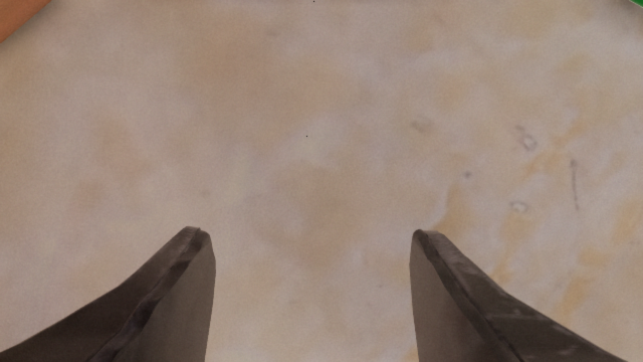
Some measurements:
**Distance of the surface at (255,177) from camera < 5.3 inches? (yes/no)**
no

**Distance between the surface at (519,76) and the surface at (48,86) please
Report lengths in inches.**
about 6.7 inches

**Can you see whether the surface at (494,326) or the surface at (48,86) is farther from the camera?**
the surface at (48,86)

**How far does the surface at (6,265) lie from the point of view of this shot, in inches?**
about 10.5 inches

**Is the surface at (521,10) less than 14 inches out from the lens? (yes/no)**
yes

